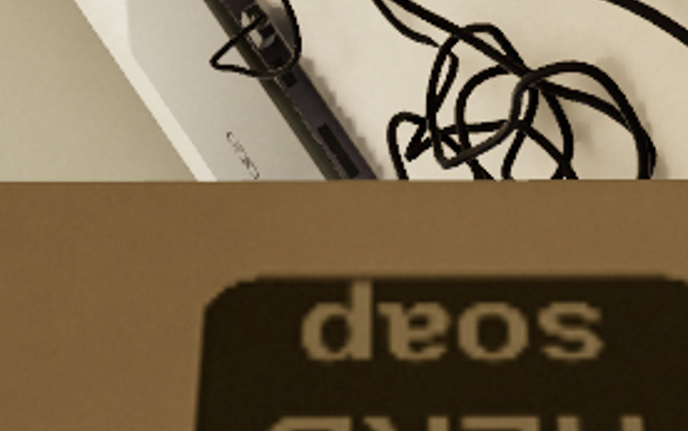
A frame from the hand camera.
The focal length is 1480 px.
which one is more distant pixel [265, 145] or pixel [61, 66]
Pixel [61, 66]
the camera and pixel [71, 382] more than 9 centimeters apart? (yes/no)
Yes
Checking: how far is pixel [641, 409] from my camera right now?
~12.0 centimeters
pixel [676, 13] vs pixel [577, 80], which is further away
Pixel [577, 80]
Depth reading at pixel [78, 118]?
~132.1 centimeters
